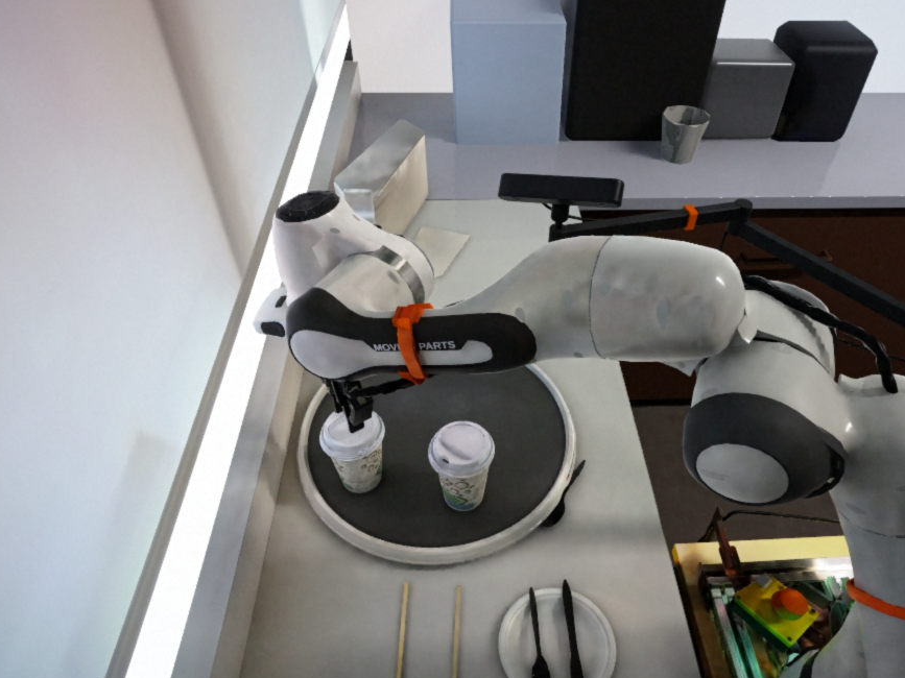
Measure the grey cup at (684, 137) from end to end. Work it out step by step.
Physical size ≈ 15.7 cm
Opposite edges: (684, 163), (686, 105)
Apparent size = √((686 - 684)² + (163 - 105)²) = 58 px
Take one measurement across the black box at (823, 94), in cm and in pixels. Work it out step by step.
Physical size ≈ 31.8 cm
Opposite edges: (822, 141), (826, 21)
Apparent size = √((826 - 822)² + (141 - 21)²) = 120 px
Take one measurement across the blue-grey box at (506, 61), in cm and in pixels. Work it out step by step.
Physical size ≈ 28.6 cm
Opposite edges: (451, 61), (563, 61)
Apparent size = 563 - 451 = 112 px
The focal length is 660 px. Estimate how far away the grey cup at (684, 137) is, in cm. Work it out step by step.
Distance from the camera = focal length · physical size / apparent size = 660 · 15.7 / 58 = 178.7 cm
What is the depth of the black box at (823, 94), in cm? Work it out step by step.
Distance from the camera = focal length · physical size / apparent size = 660 · 31.8 / 120 = 174.9 cm
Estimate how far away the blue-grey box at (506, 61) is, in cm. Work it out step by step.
Distance from the camera = focal length · physical size / apparent size = 660 · 28.6 / 112 = 168.5 cm
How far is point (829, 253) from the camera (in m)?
1.815
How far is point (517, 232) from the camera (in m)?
1.551
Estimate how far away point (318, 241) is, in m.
0.682
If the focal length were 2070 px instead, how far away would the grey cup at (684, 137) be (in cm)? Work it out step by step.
Distance from the camera = focal length · physical size / apparent size = 2070 · 15.7 / 58 = 560.3 cm
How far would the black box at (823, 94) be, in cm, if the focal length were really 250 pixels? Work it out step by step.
Distance from the camera = focal length · physical size / apparent size = 250 · 31.8 / 120 = 66.2 cm
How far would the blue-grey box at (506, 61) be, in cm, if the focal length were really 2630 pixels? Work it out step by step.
Distance from the camera = focal length · physical size / apparent size = 2630 · 28.6 / 112 = 671.6 cm
